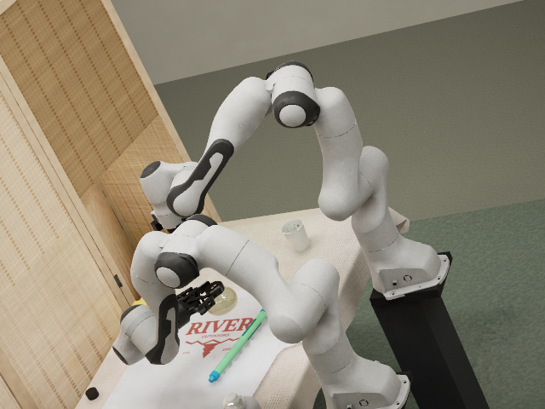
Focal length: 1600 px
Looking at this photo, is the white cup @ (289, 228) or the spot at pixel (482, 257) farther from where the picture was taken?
The spot at pixel (482, 257)
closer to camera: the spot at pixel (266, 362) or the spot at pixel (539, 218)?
The spot at pixel (266, 362)
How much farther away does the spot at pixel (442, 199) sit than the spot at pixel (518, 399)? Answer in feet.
3.8 ft
